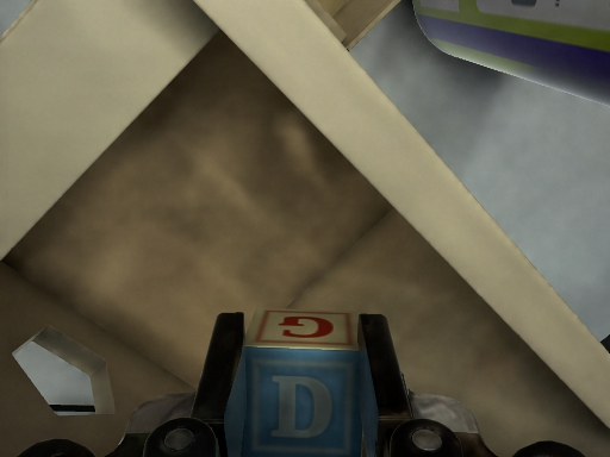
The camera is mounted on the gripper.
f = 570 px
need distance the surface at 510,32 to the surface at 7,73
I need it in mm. 121 mm or so.
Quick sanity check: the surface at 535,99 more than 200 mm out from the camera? yes
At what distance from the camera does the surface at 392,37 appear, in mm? Roughly 215 mm from the viewpoint.
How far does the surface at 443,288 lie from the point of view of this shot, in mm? I'd say 184 mm.
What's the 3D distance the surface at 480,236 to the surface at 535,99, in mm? It comes to 174 mm.
